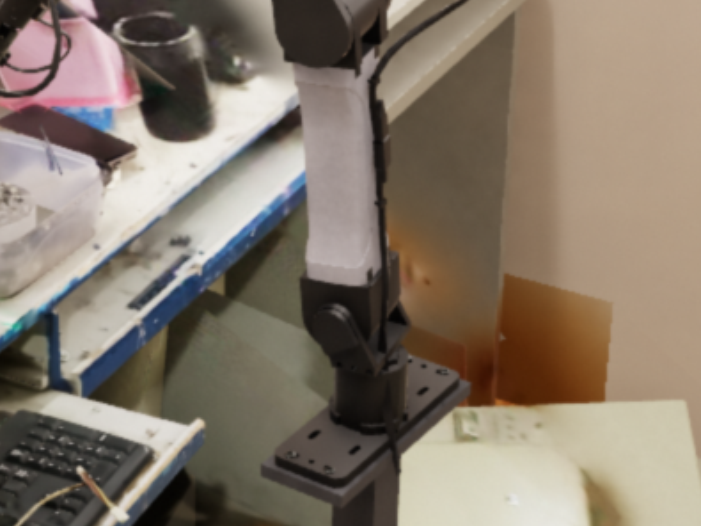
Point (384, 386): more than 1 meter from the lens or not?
Yes
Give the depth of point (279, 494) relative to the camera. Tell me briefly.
Depth: 3.16 meters.
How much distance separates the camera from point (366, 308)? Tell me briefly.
Around 2.06 meters.
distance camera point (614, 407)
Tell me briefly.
It's about 3.20 meters away.
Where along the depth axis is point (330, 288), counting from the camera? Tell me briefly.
It's roughly 2.06 meters from the lens.
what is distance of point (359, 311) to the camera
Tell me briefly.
About 2.06 meters.
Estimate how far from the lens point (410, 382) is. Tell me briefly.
That's 2.19 meters.
